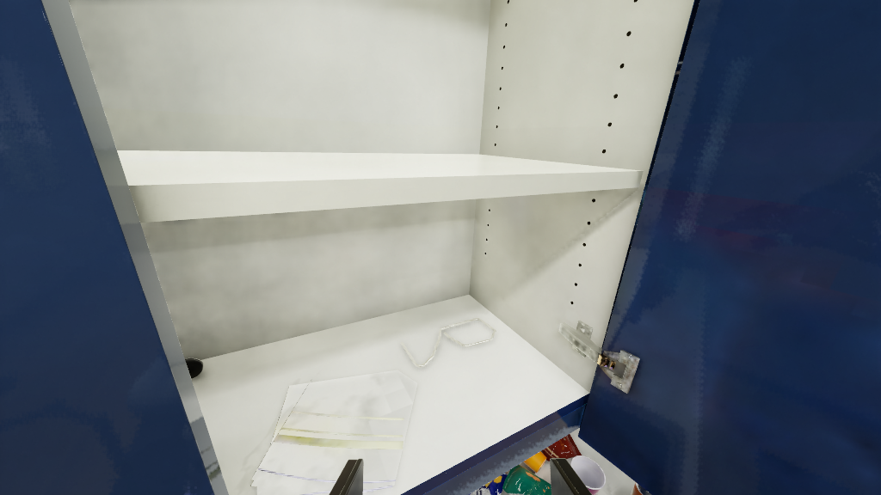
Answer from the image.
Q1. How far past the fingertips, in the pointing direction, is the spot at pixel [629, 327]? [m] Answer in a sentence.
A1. The approach depth from the fingertips to the spot at pixel [629, 327] is about 0.223 meters.

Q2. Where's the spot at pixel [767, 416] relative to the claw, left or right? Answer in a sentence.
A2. In the photo, the spot at pixel [767, 416] is found to the right of the gripper.

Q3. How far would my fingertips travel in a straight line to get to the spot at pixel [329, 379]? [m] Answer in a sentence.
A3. The spot at pixel [329, 379] lies roughly 0.374 meters from the fingertips.

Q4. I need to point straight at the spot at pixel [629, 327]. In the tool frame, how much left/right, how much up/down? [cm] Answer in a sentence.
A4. The alignment correction needed for the spot at pixel [629, 327] in gripper coordinates is 23.1 centimeters to the right and 3.9 centimeters up.

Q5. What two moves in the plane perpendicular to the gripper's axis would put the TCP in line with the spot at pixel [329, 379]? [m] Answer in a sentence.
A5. In the tool frame, pointing the fingers straight at the spot at pixel [329, 379] calls for a shift of 0.181 meters to the left and 0.052 meters down.

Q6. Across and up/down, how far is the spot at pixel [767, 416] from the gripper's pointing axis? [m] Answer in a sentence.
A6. To line the gripper up with the spot at pixel [767, 416] in its own frame, it should move 0.311 meters to the right and 0.036 meters down.

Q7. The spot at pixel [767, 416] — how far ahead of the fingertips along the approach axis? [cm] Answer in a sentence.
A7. Counting only the direction the gripper points, the spot at pixel [767, 416] is ahead of the jaw tips by 14.7 centimeters.

